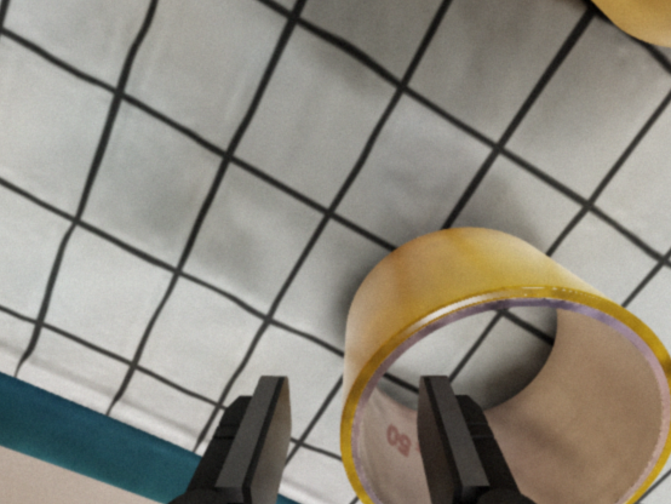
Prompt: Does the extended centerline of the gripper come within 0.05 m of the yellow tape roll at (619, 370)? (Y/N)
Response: N

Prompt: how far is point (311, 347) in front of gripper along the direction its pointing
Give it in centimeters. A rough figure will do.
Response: 5 cm

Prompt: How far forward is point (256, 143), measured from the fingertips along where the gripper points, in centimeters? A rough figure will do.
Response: 5 cm

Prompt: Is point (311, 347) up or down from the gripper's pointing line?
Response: Down

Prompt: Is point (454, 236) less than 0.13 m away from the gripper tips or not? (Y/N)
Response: Y

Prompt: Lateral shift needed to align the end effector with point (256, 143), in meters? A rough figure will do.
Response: Left: 0.03 m

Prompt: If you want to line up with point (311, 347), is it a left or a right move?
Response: Left

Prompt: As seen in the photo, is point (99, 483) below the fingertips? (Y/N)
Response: Y

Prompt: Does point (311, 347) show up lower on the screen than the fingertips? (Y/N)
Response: N

